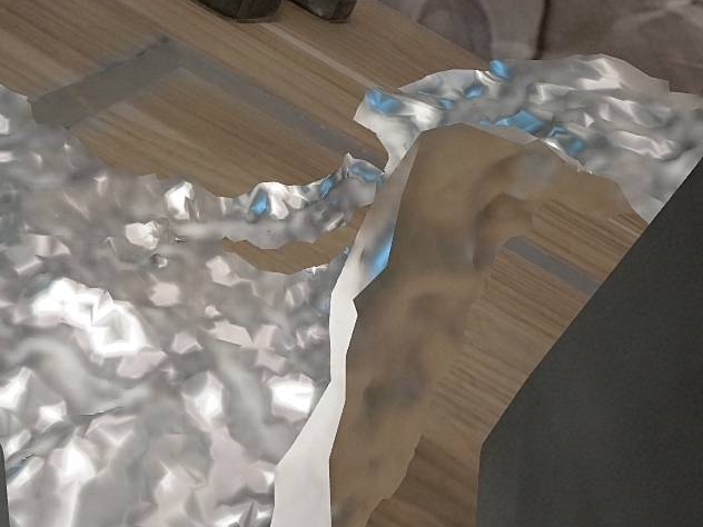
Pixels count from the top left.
1. In the wrist-mounted camera's picture, how far above or below the tool's aim does the surface at (465, 178) appear? (Unit: inches) Answer in a sentence.
Go 1.3 in up.
2. How big is the gap between the gripper tips and the surface at (70, 406)? (Unit: inches) Tell me briefly.
About 2.4 in straight-line.
3. Tell the distance of the fingers tips to the surface at (32, 332). (Unit: inches) Tell me briefly.
About 3.1 in.
4. In which lateral direction, left or right, does the surface at (465, 178) sit relative to the gripper? Tell me briefly.
Confirmed: right.
5. What's the along-axis gap between the gripper tips and the surface at (465, 178)? (Unit: inches) Tell me briefly.
0.6 in.
